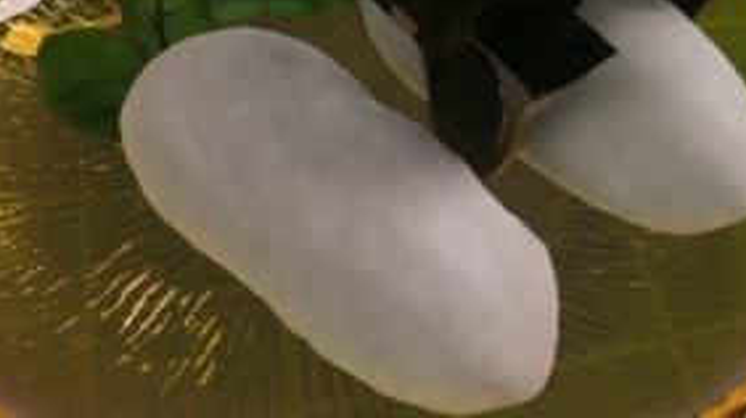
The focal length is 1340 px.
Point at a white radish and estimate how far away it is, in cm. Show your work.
Position in the image: (223, 146)
Endpoints: (225, 267), (370, 95)
Span in the image = √((370 − 225)² + (267 − 95)²) = 225 px
True span ≈ 5.1 cm
Depth = focal length × true span ÷ span in the image = 1340 × 5.1 ÷ 225 = 30.4 cm
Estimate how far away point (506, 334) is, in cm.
27.7
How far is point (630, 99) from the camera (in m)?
0.317
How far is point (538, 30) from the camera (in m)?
0.280
